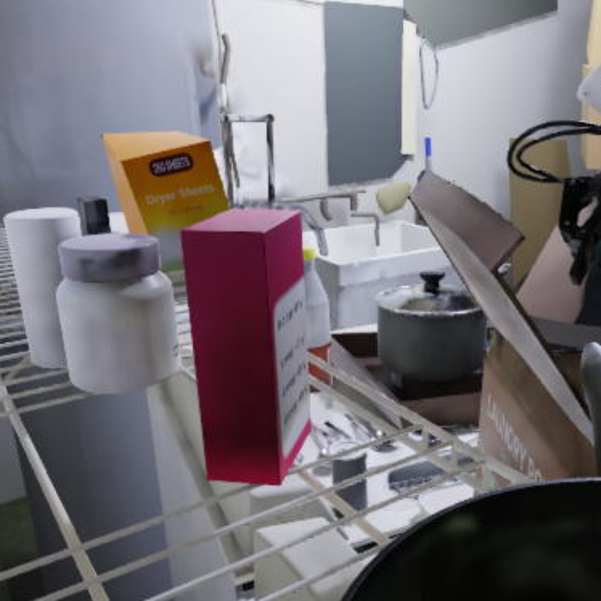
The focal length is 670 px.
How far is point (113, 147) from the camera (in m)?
0.664
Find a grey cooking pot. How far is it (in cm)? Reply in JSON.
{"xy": [463, 343], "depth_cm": 108.1}
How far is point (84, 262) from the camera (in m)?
0.430
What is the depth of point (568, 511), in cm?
24.2
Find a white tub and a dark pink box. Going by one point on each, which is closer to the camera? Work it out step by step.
White tub: at (103, 349), depth: about 44.2 cm
Dark pink box: at (233, 372), depth: about 32.7 cm
Comparison: 32.7 < 44.2
Closer to the camera: dark pink box
